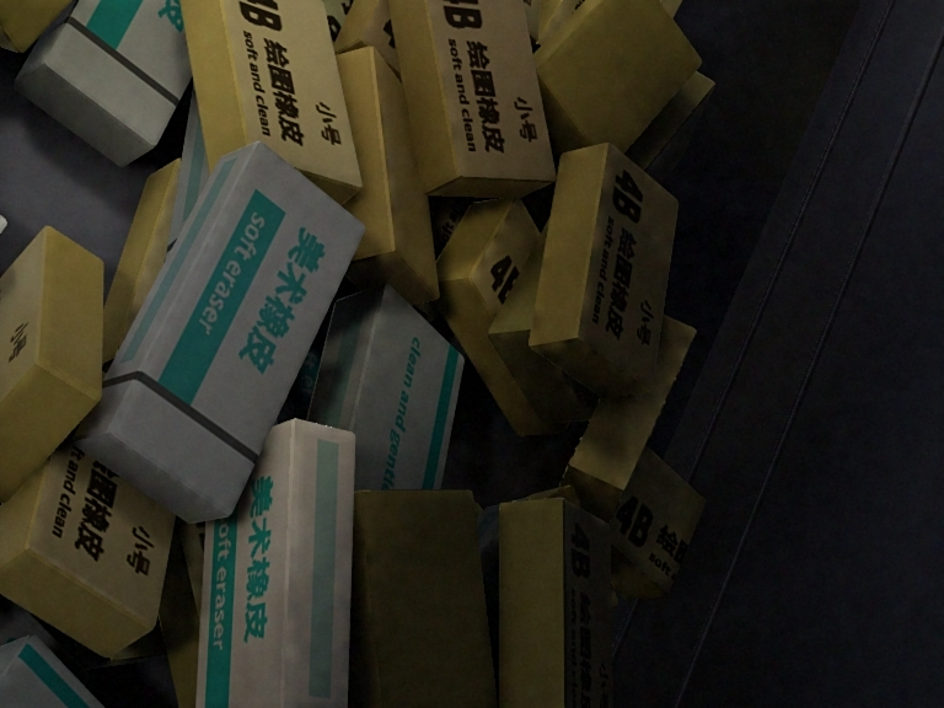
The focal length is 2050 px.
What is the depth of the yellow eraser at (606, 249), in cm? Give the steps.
Real size ≈ 4.0 cm
Endpoints: (587, 386), (621, 152)
Size in the image = √((621 − 587)² + (386 − 152)²) = 236 px
Depth = focal length × real size ÷ size in the image = 2050 × 4.0 ÷ 236 = 34.7 cm
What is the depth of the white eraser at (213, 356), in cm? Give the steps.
Real size ≈ 5.2 cm
Endpoints: (143, 492), (307, 179)
Size in the image = √((307 − 143)² + (492 − 179)²) = 353 px
Depth = focal length × real size ÷ size in the image = 2050 × 5.2 ÷ 353 = 30.2 cm
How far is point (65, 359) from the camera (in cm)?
27.0
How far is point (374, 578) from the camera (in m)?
0.286
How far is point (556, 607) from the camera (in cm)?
29.6
